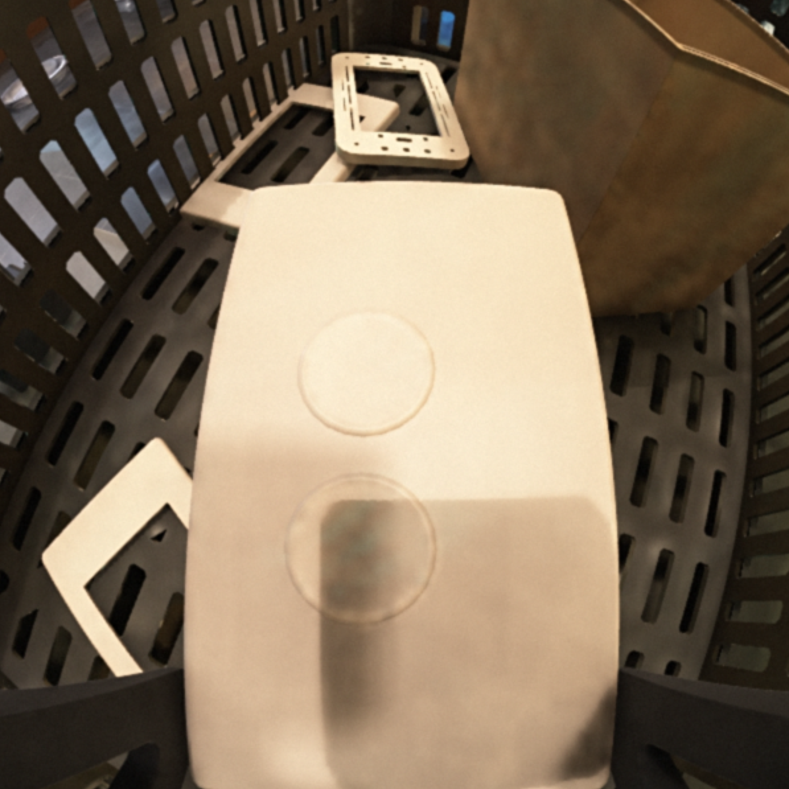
### Relative to the gripper's current aim, how far over and up or down is the brown cardboard box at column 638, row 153? [m] Reply in plain English.
I'd say 0.062 meters to the right and 0.116 meters up.

### Tell me whether the jaws would still fall short of the brown cardboard box once pushed 0.015 meters along their axis.
yes

